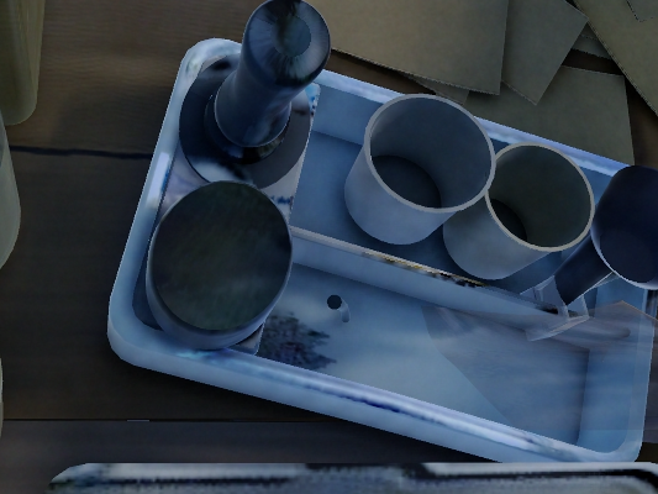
The distance from the camera to the black coffee leveller located at 190,287 is 380 millimetres.
Of the rectangular card located at 656,57 and the black tamper located at 251,94, the one farther from the camera is the rectangular card.
Between the small grey container located at 400,203 and the black scoop located at 636,232, the one more in the foreground is the black scoop.
The spot at pixel 129,395 sits 445 millimetres from the camera.
The distance between the camera and the spot at pixel 206,20 comes out to 510 millimetres.
The depth of the spot at pixel 505,452 is 444 millimetres.
